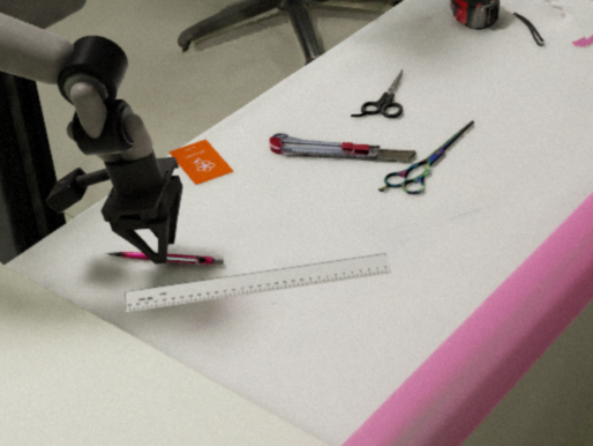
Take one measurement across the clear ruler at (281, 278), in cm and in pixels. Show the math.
Physical size ~ 30.9 cm
Endpoints: (125, 302), (388, 262)
Size in pixels = sqrt((388 - 125)**2 + (302 - 262)**2) = 266 px
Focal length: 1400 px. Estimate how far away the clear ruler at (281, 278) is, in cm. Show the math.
Distance from the camera = focal length * physical size / size in pixels = 1400 * 30.9 / 266 = 162.6 cm
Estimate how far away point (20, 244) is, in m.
2.240
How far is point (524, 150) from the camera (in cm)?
184.6
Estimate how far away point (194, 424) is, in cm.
144.0
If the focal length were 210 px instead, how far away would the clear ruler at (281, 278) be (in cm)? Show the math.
Distance from the camera = focal length * physical size / size in pixels = 210 * 30.9 / 266 = 24.4 cm
